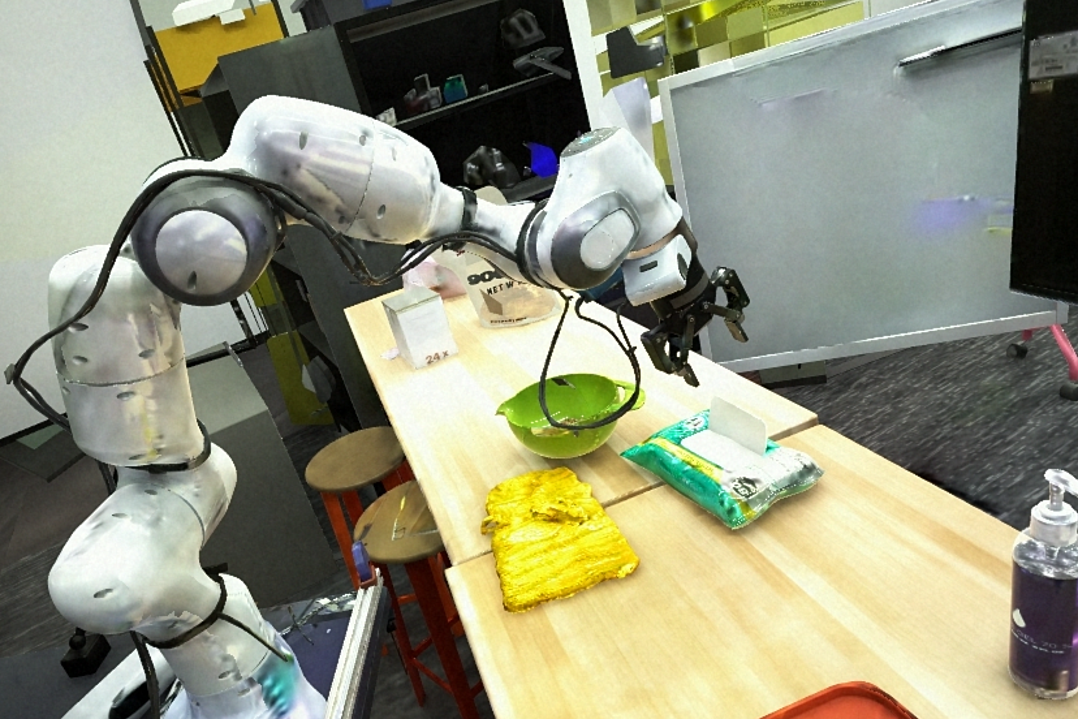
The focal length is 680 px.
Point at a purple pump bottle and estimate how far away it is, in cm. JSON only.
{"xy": [1042, 659], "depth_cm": 55.6}
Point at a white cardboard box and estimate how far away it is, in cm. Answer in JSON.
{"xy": [431, 327], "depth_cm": 164.8}
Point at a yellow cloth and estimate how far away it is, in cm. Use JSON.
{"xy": [574, 529], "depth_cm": 93.0}
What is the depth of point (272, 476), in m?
2.475
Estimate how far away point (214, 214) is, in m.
0.523
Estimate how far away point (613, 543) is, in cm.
88.2
